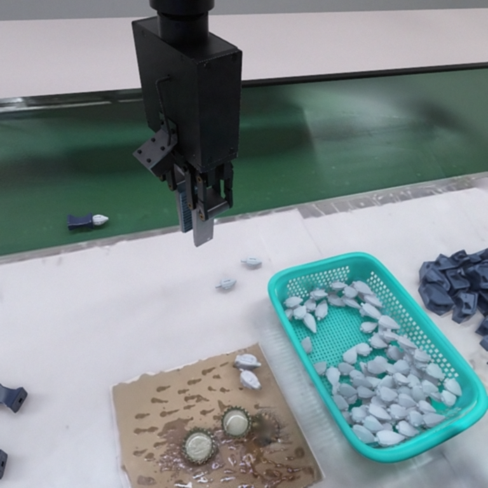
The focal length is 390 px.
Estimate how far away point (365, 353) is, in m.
0.444
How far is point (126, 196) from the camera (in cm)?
61.5
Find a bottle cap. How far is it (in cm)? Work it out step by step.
Pixel: (201, 440)
Edges: (183, 438), (213, 451)
Span in pixels = sqrt((213 - 183)**2 + (451 - 438)**2) = 33 px
Actual span ~ 3.1 cm
Distance = focal length * actual span / span in pixels = 390 * 3.1 / 33 = 36.6 cm
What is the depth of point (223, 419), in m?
0.385
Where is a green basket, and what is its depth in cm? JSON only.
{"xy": [361, 269], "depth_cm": 49.3}
